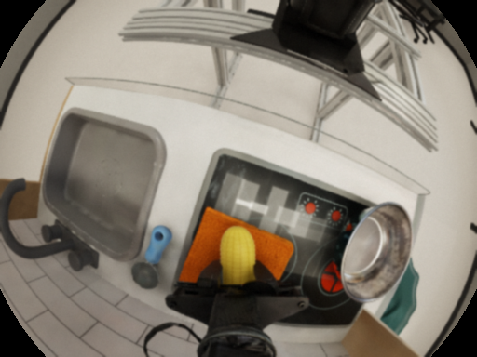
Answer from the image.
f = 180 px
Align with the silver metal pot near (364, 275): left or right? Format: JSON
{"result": "right"}
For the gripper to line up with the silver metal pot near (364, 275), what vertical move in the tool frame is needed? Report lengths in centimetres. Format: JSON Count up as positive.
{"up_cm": -3.7}
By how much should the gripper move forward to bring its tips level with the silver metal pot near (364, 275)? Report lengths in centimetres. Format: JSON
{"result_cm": 1.4}
